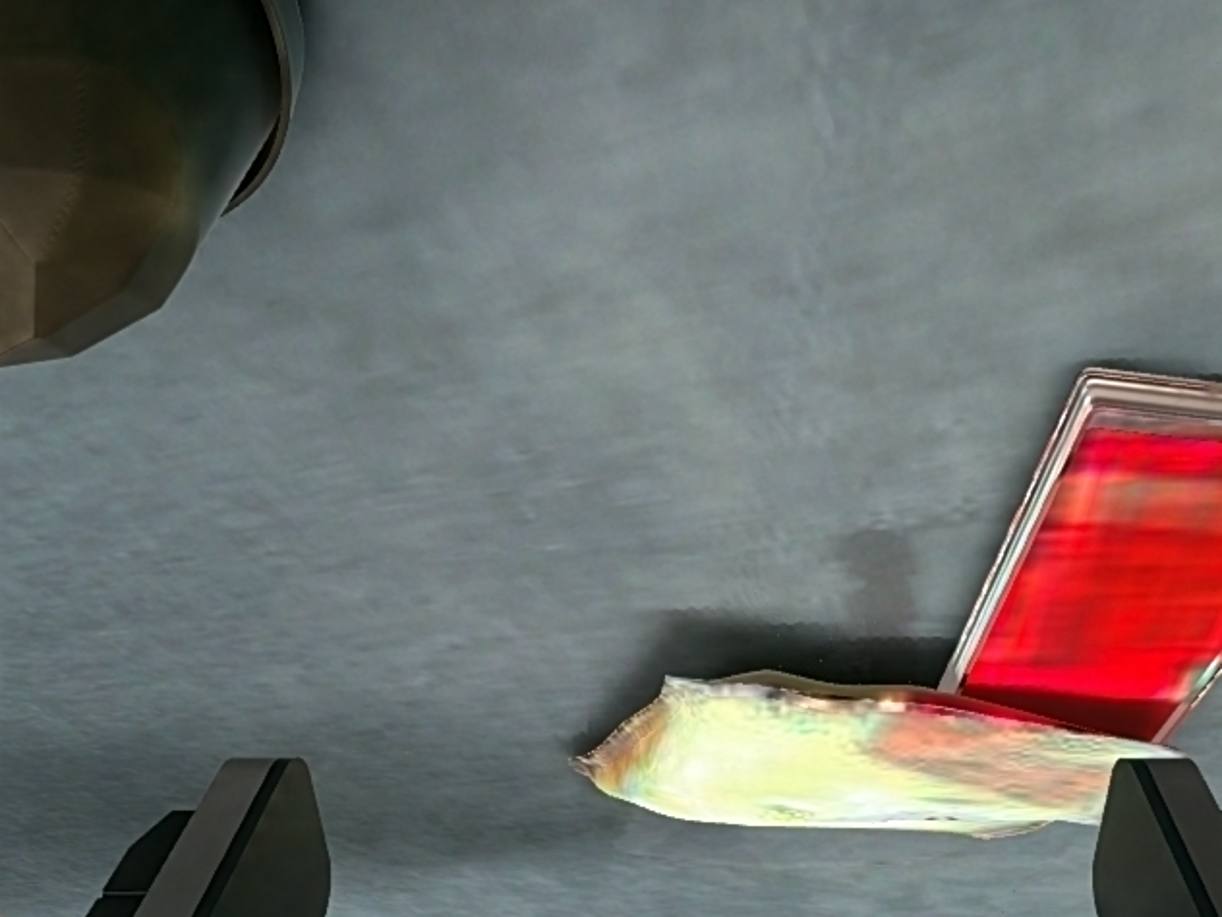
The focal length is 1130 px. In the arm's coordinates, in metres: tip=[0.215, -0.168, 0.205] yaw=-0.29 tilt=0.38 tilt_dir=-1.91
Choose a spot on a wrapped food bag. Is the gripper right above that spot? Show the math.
Wrapped food bag: pixel (901, 755)
Spot straight below the gripper: (733, 133)
Offset right in the image ≈ 0.050 m
Offset up in the image ≈ -0.186 m
Image right, in the arm's axes = (cos(yaw), sin(yaw)) = (cos(-0.29), sin(-0.29)) = (0.958, -0.286)
Image up, in the arm's axes = (-sin(yaw), cos(yaw)) = (0.286, 0.958)
Move = offset right × image right + offset up × image up = 0.050 × (0.958, -0.286) + (-0.186) × (0.286, 0.958) = (-0.005, -0.192) m
Goal = tip + move = (0.215, -0.168) + (-0.005, -0.192) = (0.210, -0.360) m
Length of the move = √((-0.005)² + (-0.192)²) = 0.192 m
Lined up (within 0.02 m)? 0.192 ≥ 0.02, so no
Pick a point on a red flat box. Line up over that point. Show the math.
Red flat box: pixel (1184, 554)
Spot straight below the gripper: (733, 133)
Offset right in the image ≈ 0.114 m
Offset up in the image ≈ -0.108 m
Image right, in the arm's axes = (cos(yaw), sin(yaw)) = (cos(-0.29), sin(-0.29)) = (0.958, -0.286)
Image up, in the arm's axes = (-sin(yaw), cos(yaw)) = (0.286, 0.958)
Move = offset right × image right + offset up × image up = 0.114 × (0.958, -0.286) + (-0.108) × (0.286, 0.958) = (0.078, -0.136) m
Goal = tip + move = (0.215, -0.168) + (0.078, -0.136) = (0.293, -0.304) m
Length of the move = √(0.078² + (-0.136)²) = 0.157 m
Already lined up (within 0.02 m)? 0.157 ≥ 0.02, so no
